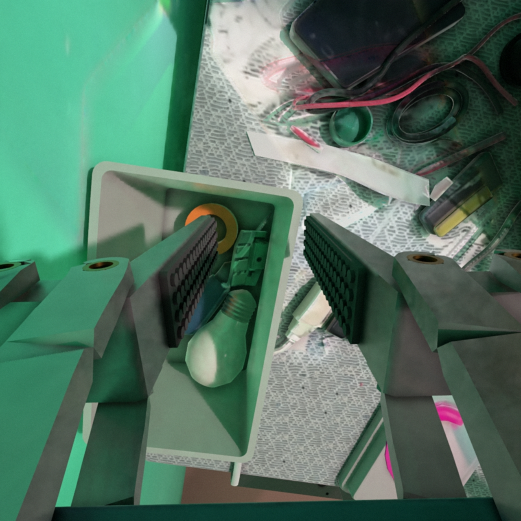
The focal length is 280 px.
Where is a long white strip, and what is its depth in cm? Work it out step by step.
Position in the image: (331, 156)
Opposite edges: (250, 142), (442, 193)
Size in pixels = √((442 − 250)² + (193 − 142)²) = 199 px
Real size ≈ 14.6 cm
Depth = focal length × real size ÷ size in pixels = 280 × 14.6 ÷ 199 = 20.5 cm
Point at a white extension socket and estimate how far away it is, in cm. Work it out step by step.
Position in the image: (314, 313)
Opposite edges: (298, 306), (323, 325)
Size in pixels = √((323 − 298)² + (325 − 306)²) = 31 px
Real size ≈ 2.7 cm
Depth = focal length × real size ÷ size in pixels = 280 × 2.7 ÷ 31 = 24.4 cm
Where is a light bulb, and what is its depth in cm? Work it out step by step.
Position in the image: (224, 336)
Opposite edges: (195, 380), (256, 305)
Size in pixels = √((256 − 195)² + (380 − 305)²) = 97 px
Real size ≈ 7.3 cm
Depth = focal length × real size ÷ size in pixels = 280 × 7.3 ÷ 97 = 21.1 cm
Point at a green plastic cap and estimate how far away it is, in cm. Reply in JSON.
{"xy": [350, 132], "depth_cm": 22.2}
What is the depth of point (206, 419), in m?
0.201
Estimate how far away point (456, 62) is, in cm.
19.4
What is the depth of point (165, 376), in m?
0.236
